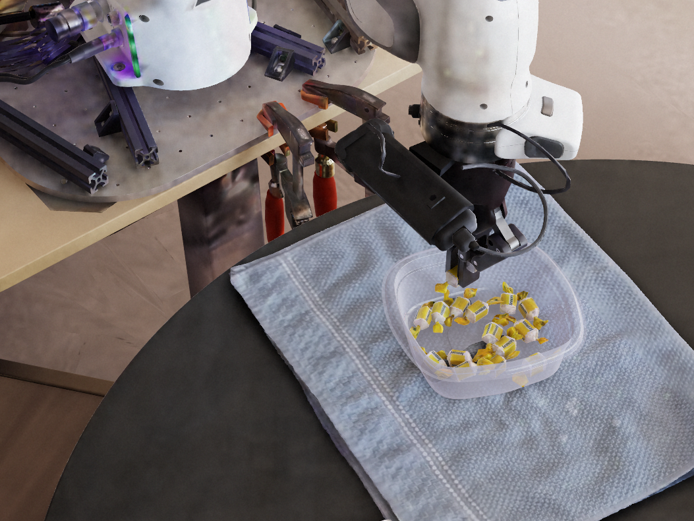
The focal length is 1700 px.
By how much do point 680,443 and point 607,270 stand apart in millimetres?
216

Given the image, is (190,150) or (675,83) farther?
(675,83)

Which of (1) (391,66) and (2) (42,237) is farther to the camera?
(1) (391,66)

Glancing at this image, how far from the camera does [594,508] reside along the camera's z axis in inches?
57.61

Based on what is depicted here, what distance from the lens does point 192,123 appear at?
6.011 ft

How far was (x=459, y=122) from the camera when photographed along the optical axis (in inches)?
52.49

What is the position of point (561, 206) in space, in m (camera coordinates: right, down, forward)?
(0.218, -0.055, 1.729)

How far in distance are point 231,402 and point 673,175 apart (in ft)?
1.754

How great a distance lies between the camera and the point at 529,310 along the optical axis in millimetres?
1603

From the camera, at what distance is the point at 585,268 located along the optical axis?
5.442 feet

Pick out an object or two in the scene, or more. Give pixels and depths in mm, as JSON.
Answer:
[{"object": "sweet", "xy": [500, 349], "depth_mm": 1568}, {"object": "flat grey slab", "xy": [65, 206], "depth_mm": 1759}]

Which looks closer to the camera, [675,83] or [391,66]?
[391,66]

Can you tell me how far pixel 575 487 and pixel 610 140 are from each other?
1.503m

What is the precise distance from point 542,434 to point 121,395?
0.386m

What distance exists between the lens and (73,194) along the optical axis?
1.758 m

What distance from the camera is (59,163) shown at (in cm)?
176.0

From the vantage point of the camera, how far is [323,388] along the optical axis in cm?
155.6

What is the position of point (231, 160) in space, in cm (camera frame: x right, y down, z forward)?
(-12.4, -10.7, 181.2)
